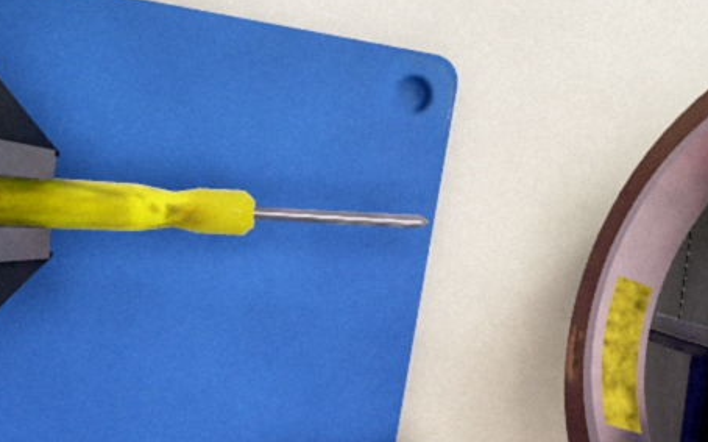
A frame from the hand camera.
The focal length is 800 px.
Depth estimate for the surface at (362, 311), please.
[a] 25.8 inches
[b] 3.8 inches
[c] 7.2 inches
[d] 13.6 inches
[c] 7.2 inches
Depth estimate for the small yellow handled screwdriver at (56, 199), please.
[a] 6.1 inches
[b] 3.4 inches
[a] 6.1 inches
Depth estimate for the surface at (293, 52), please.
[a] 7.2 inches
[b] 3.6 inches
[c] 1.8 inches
[a] 7.2 inches
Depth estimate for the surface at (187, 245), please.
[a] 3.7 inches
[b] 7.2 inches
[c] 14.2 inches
[b] 7.2 inches
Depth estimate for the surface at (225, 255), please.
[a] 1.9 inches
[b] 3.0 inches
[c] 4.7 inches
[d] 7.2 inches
[d] 7.2 inches
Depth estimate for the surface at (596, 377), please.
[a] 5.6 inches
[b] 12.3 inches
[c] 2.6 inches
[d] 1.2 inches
[a] 5.6 inches
